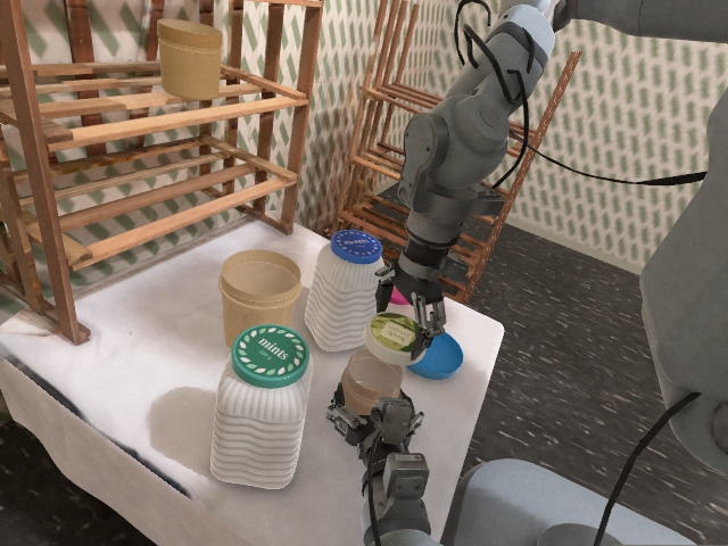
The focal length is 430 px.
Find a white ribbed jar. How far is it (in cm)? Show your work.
Pixel: (263, 432)
Opposite edges: (215, 409), (303, 423)
Span in the image = sqrt((303 - 215)^2 + (423 - 409)^2) = 89 px
Real span: about 10.1 cm
Depth = focal length * real span / span in the image = 430 * 10.1 / 89 = 48.8 cm
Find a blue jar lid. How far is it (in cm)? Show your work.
Pixel: (366, 245)
Opposite edges: (331, 240), (380, 253)
Span in the image = sqrt((380 - 331)^2 + (253 - 240)^2) = 51 px
Real span: about 8.4 cm
Depth = focal length * real span / span in the image = 430 * 8.4 / 51 = 70.8 cm
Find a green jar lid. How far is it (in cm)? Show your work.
Pixel: (271, 345)
Opposite edges: (231, 356), (309, 356)
Span in the image = 309 - 231 = 78 px
Real span: about 8.5 cm
Depth = focal length * real span / span in the image = 430 * 8.5 / 78 = 46.9 cm
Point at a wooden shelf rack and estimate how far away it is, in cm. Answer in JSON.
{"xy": [11, 49], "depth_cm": 45.6}
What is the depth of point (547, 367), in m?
1.61
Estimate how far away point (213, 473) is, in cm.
55.5
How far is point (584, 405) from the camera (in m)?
1.49
